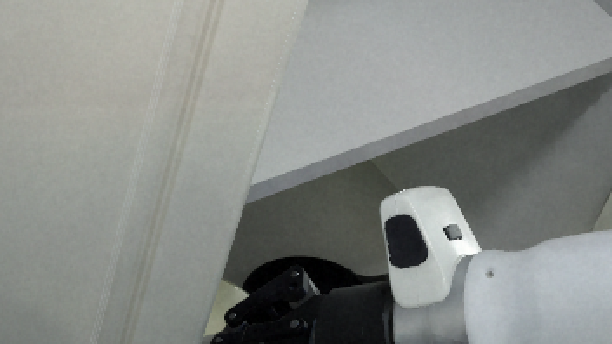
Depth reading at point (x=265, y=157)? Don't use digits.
one thousand one hundred eleven millimetres

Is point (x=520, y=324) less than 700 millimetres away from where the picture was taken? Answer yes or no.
no

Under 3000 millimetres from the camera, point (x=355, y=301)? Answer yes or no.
yes

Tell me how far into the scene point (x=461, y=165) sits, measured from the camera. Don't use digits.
one thousand four hundred fifty-six millimetres

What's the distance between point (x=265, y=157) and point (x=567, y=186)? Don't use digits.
three hundred thirty-three millimetres

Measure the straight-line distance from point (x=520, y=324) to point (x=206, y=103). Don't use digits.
two hundred forty-eight millimetres

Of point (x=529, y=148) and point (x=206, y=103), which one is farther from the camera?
point (x=529, y=148)

